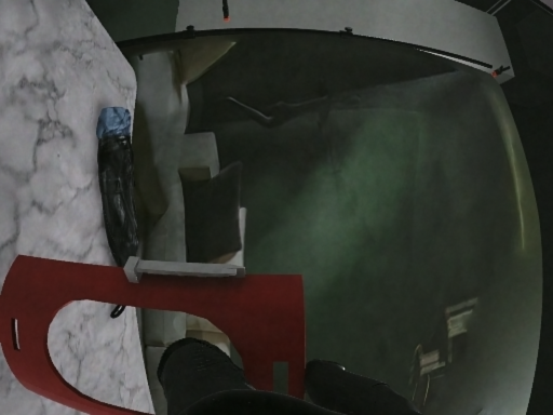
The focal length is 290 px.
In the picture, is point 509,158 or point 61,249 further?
point 509,158

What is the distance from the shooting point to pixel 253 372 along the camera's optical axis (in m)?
0.11

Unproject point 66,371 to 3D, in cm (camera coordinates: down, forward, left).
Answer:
(17.0, 20.7, 21.8)

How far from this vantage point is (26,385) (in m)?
0.11

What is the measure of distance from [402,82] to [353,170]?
39.6 centimetres

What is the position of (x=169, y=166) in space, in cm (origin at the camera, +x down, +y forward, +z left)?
(-11.1, 74.5, 29.5)

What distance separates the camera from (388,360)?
0.66 m

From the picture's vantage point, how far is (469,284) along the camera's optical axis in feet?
2.34

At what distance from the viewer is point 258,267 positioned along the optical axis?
0.69 meters

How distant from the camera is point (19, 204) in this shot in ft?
0.59

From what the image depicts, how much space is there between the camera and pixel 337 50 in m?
0.86

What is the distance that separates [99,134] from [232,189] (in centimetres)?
42.7

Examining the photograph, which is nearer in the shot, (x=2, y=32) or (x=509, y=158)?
(x=2, y=32)

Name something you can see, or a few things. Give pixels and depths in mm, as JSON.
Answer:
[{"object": "red panel", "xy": [271, 324], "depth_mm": 121}, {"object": "black umbrella", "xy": [117, 191], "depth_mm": 329}]

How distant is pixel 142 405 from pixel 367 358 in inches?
22.15

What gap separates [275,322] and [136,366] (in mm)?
404

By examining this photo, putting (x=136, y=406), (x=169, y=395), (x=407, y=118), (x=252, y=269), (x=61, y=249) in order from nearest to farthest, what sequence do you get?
(x=169, y=395)
(x=61, y=249)
(x=136, y=406)
(x=252, y=269)
(x=407, y=118)

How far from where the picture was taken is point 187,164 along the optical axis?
746 millimetres
